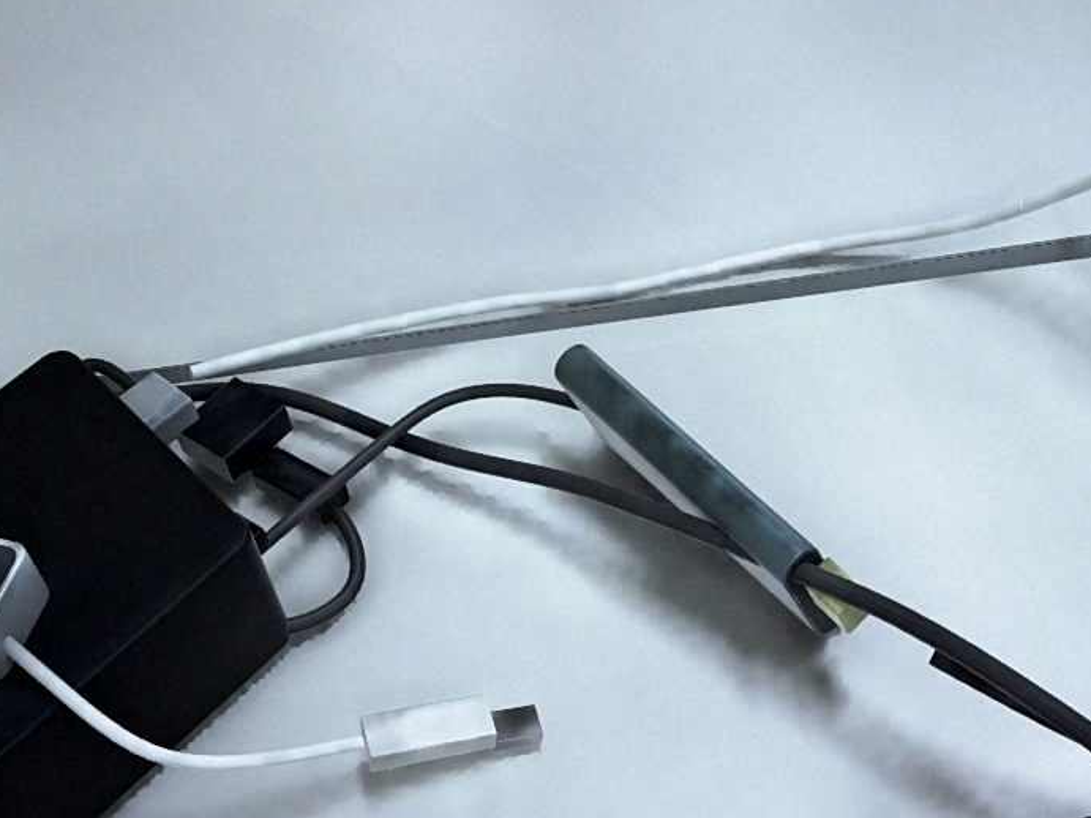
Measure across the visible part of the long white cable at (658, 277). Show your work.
Real size ≈ 27.7 cm
Edge pixels: (189, 368), (1021, 207)
Apparent size = √((1021 − 189)² + (368 − 207)²) = 847 px
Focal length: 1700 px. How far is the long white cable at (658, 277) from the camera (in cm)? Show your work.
Depth = focal length × real size ÷ apparent size = 1700 × 27.7 ÷ 847 = 55.6 cm
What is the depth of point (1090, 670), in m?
0.486
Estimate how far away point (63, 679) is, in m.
0.443
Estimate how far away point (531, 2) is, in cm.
70.5
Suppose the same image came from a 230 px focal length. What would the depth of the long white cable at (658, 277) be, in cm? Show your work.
Depth = focal length × real size ÷ apparent size = 230 × 27.7 ÷ 847 = 7.5 cm
